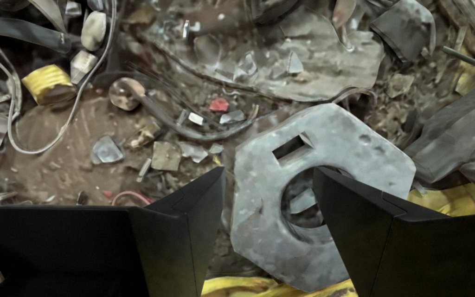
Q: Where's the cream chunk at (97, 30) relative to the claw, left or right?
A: left
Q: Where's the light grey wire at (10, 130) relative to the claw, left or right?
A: left
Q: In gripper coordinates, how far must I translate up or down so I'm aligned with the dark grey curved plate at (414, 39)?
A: up 7.8 cm
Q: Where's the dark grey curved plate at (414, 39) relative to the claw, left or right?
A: right
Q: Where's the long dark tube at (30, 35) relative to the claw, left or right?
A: left
